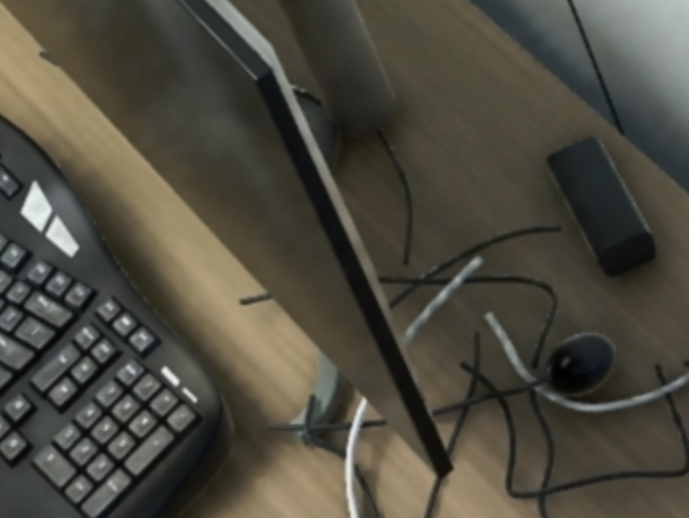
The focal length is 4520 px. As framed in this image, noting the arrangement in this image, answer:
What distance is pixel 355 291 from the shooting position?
2.697 m

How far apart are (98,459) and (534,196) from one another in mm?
352

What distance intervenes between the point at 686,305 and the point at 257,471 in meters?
0.305

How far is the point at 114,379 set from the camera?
3037mm

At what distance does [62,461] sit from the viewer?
301.4cm

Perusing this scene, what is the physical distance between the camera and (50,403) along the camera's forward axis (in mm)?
3048

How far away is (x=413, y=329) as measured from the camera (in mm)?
3010

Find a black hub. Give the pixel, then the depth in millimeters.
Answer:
(622, 234), 3005 millimeters

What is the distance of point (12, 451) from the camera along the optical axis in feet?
9.954

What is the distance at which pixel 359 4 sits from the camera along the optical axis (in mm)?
3230

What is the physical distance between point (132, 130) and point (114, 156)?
0.175m

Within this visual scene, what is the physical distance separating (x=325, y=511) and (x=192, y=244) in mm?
257

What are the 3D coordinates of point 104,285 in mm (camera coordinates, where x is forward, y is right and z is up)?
(3079, -163, -18)

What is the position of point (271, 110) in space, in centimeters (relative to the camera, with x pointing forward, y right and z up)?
(255.7, -4.1, 8.4)

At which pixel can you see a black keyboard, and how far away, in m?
(4, 277), 3.107 m

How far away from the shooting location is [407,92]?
3171 mm
